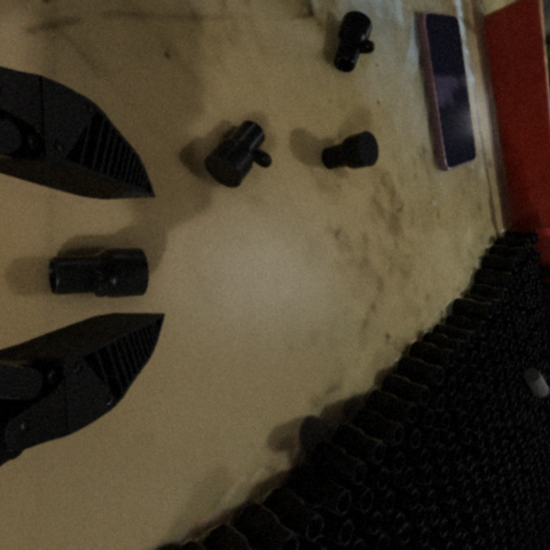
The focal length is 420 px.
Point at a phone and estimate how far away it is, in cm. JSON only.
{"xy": [440, 28], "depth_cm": 46.1}
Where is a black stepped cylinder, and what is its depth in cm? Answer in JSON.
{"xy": [95, 279], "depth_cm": 20.0}
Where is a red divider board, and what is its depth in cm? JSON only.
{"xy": [531, 206], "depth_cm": 61.5}
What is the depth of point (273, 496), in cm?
30.8
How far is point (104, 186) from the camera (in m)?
0.149
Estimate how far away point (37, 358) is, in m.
0.117
